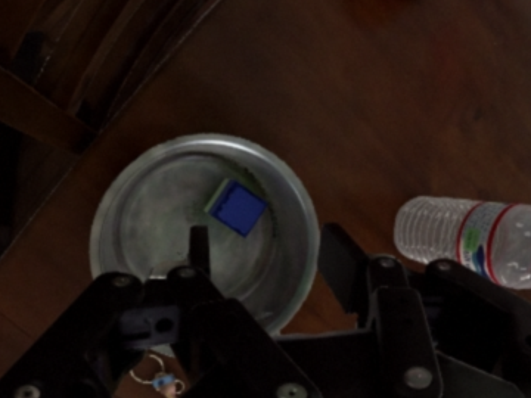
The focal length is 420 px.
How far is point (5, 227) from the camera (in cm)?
89.6
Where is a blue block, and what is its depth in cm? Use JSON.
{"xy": [226, 210], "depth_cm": 29.8}
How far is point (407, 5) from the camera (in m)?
0.394
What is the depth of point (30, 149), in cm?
103.1
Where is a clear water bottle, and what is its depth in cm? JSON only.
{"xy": [459, 227], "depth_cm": 28.1}
